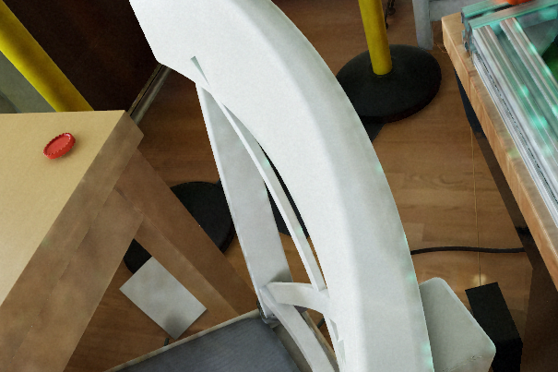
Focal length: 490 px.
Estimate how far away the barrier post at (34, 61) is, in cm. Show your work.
Actual size ≈ 6.0 cm
Endpoints: (21, 73), (45, 53)
Size in pixels = √((45 − 21)² + (73 − 53)²) = 31 px
Distance from the camera = focal length × actual size ÷ size in pixels = 490 × 6.0 ÷ 31 = 94.8 cm
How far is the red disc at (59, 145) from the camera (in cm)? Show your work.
Actual size ≈ 3.3 cm
Endpoints: (46, 156), (73, 135)
Size in pixels = √((73 − 46)² + (156 − 135)²) = 34 px
Distance from the camera = focal length × actual size ÷ size in pixels = 490 × 3.3 ÷ 34 = 47.6 cm
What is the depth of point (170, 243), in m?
0.614
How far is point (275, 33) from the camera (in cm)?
24.1
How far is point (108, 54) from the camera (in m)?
1.679
